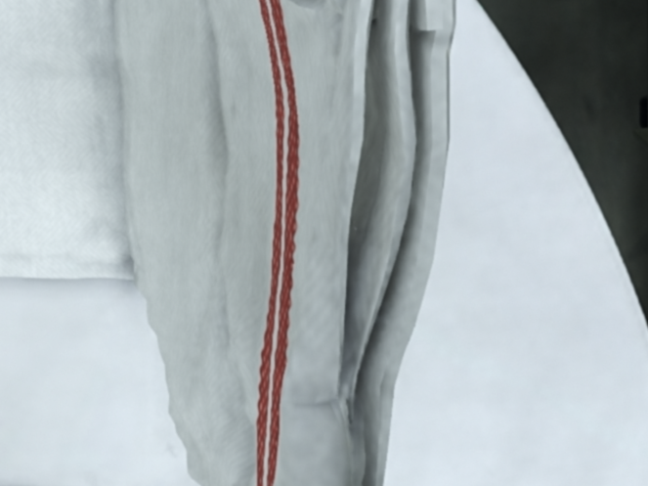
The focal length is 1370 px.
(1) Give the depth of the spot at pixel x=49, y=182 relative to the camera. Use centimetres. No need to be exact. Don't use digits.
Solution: Forty-eight centimetres
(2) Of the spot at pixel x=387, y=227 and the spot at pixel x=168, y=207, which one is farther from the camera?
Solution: The spot at pixel x=168, y=207
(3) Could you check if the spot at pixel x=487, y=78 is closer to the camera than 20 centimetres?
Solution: No
